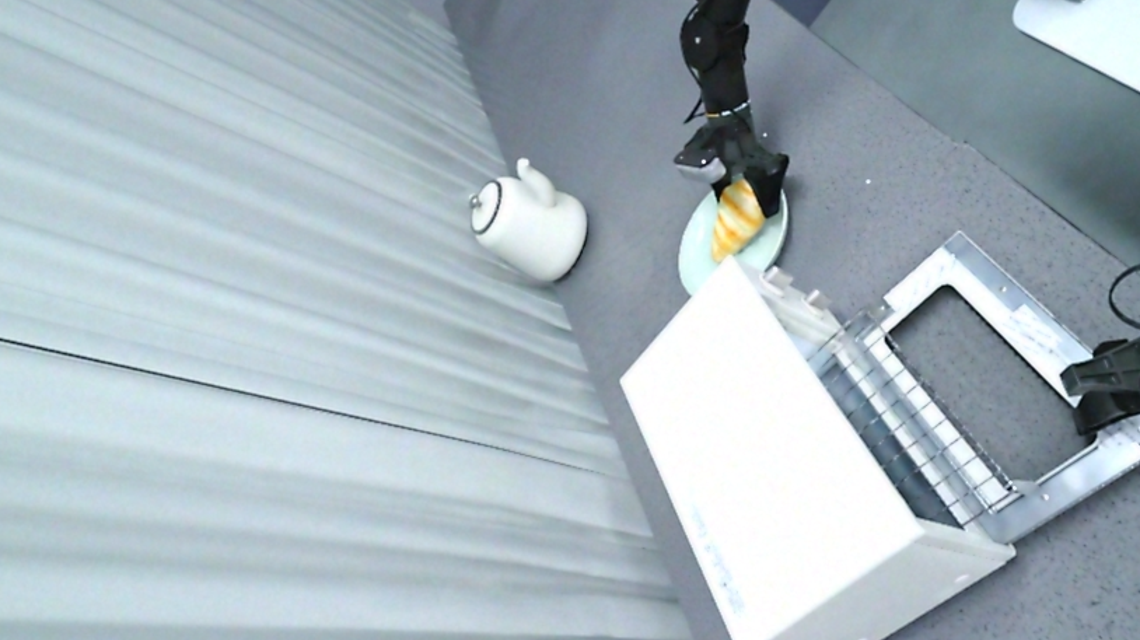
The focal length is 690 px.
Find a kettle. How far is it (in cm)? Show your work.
Location: (525, 212)
Endpoints: (484, 186), (577, 260)
Size in the image = sqrt((577 - 484)**2 + (260 - 186)**2) = 119 px
Physical size ~ 21.9 cm
Distance = focal length * physical size / size in the image = 690 * 21.9 / 119 = 127.0 cm
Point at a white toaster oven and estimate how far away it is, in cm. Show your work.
Location: (779, 443)
Endpoints: (687, 534), (1030, 294)
Size in the image = sqrt((1030 - 687)**2 + (534 - 294)**2) = 419 px
Physical size ~ 39.5 cm
Distance = focal length * physical size / size in the image = 690 * 39.5 / 419 = 65.0 cm
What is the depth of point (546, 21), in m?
1.691
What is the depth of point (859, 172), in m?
0.869
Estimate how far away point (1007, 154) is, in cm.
158.0
